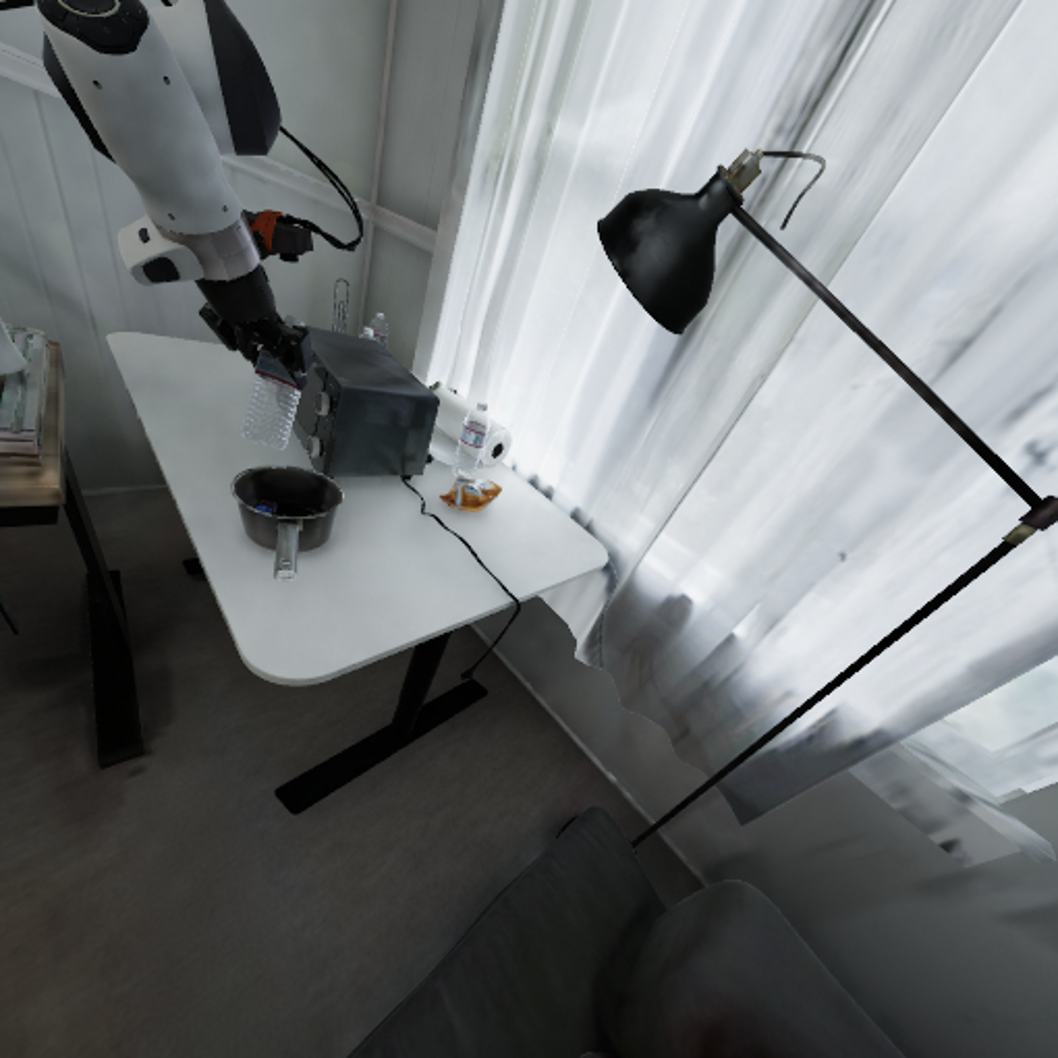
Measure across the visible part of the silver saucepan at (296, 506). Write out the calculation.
Actual size ≈ 16.1 cm
Edges: (249, 538), (334, 481)
Size in pixels = √((334 - 249)² + (538 - 481)²) = 102 px
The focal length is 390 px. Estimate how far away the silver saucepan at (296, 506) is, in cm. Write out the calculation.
Distance = focal length × actual size / size in pixels = 390 × 16.1 / 102 = 61.6 cm
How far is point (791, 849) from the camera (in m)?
0.99
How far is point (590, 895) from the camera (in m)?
0.67
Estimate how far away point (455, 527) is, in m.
0.85
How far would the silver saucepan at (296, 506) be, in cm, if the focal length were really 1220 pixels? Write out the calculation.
Distance = focal length × actual size / size in pixels = 1220 × 16.1 / 102 = 192.6 cm
